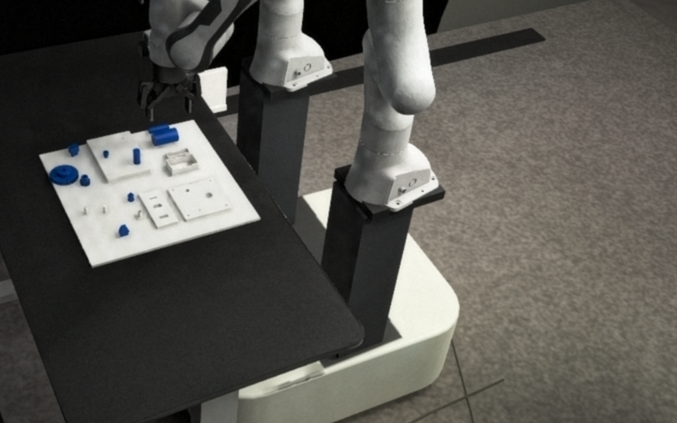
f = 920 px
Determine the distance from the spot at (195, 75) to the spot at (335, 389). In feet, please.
3
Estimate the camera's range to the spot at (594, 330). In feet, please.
10
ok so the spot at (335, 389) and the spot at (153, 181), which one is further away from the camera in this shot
spot at (335, 389)
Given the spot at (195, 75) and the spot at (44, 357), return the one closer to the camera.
spot at (44, 357)
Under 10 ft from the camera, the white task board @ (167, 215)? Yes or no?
yes
